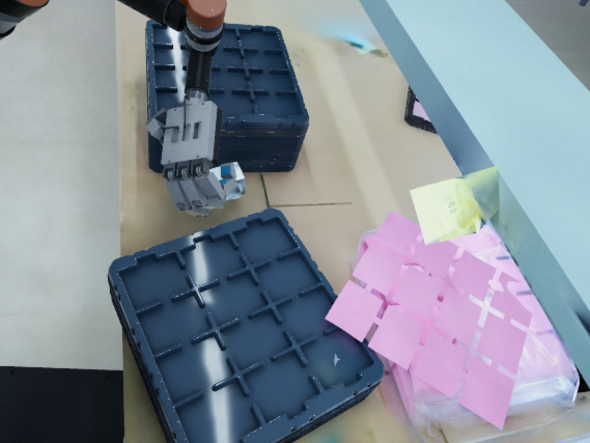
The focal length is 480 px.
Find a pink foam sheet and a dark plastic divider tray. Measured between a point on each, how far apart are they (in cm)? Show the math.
Pink foam sheet: at (432, 367), depth ≈ 80.7 cm
Dark plastic divider tray: at (255, 321), depth ≈ 82.4 cm
Offset across the image ≈ 30.5 cm
Depth offset = 82.4 - 80.7 = 1.7 cm
Distance = √(offset across the image² + depth offset²) = √(30.5² + 1.7²) = 30.5 cm
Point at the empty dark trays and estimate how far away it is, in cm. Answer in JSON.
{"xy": [284, 147], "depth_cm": 111.8}
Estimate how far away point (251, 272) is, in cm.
86.9
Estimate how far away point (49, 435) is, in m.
1.092
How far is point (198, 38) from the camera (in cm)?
90.0
